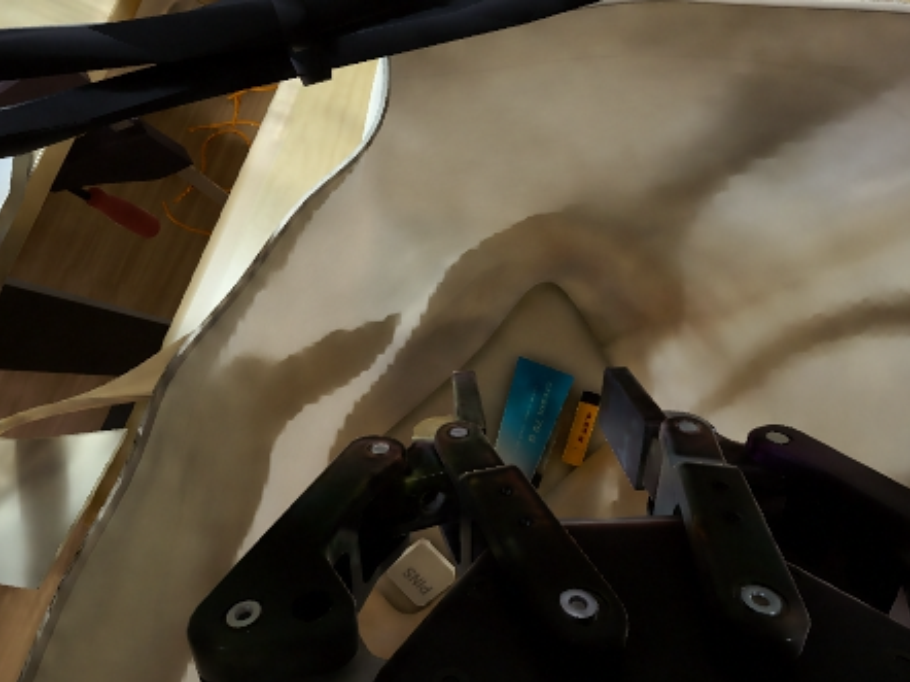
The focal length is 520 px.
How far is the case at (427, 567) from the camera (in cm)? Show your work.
Physical size ≈ 4.1 cm
Opposite edges: (403, 592), (441, 554)
Size in the image = √((441 − 403)² + (592 − 554)²) = 54 px
Depth = focal length × physical size ÷ size in the image = 520 × 4.1 ÷ 54 = 39.5 cm
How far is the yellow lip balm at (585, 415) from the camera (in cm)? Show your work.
Physical size ≈ 4.7 cm
Opposite edges: (576, 446), (592, 392)
Size in the image = √((592 − 576)² + (446 − 392)²) = 56 px
Depth = focal length × physical size ÷ size in the image = 520 × 4.7 ÷ 56 = 43.6 cm
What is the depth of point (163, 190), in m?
1.222
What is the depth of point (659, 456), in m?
0.128
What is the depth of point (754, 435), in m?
0.121
